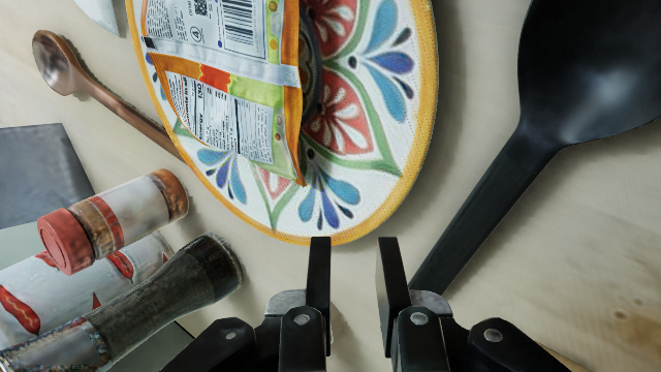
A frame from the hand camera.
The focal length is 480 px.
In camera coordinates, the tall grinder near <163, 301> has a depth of 40.3 centimetres.
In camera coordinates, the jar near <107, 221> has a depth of 40.7 centimetres.
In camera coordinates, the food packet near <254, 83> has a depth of 28.4 centimetres.
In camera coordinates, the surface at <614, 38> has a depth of 18.7 centimetres.
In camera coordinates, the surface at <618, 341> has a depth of 23.8 centimetres.
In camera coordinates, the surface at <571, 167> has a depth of 21.9 centimetres.
